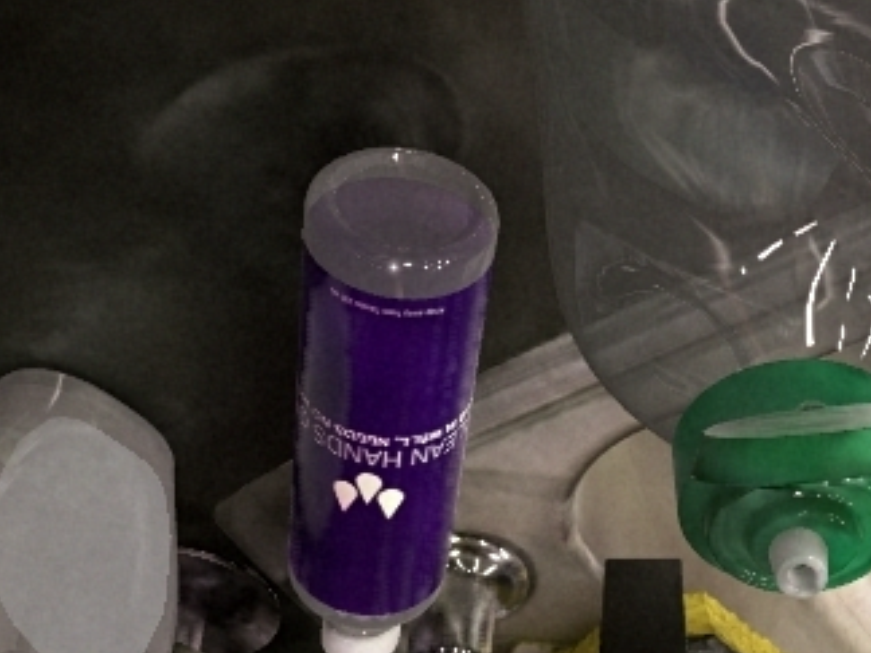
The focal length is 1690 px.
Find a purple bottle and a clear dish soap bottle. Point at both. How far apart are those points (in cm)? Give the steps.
Purple bottle: pixel (423, 299), depth ≈ 40.5 cm
Clear dish soap bottle: pixel (764, 237), depth ≈ 20.2 cm
Difference in the image plane ≈ 6.4 cm
Depth difference = 40.5 - 20.2 = 20.3 cm
Straight-line distance = √(difference in the image plane² + depth difference²) = √(6.4² + 20.3²) = 21.3 cm
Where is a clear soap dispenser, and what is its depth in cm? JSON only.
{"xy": [65, 544], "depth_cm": 45.8}
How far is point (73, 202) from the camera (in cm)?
44.5
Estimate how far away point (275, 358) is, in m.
0.487
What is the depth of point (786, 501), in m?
0.196
